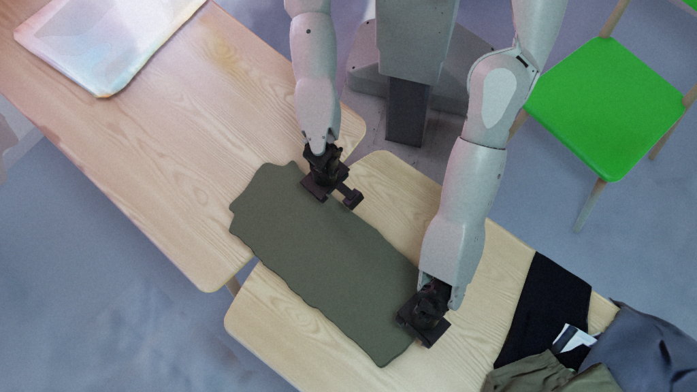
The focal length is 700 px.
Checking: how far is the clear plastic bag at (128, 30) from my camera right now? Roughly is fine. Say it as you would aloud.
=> One hundred ninety-one centimetres
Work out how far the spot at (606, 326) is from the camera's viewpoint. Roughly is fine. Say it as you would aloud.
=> One hundred sixty centimetres
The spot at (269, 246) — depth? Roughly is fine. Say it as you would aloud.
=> One hundred sixty-nine centimetres
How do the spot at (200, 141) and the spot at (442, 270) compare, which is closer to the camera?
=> The spot at (442, 270)
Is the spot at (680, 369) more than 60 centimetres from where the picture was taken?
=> Yes
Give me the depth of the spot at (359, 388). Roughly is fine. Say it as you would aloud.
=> One hundred fifty-seven centimetres
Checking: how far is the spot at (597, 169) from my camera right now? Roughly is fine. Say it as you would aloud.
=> Two hundred seven centimetres
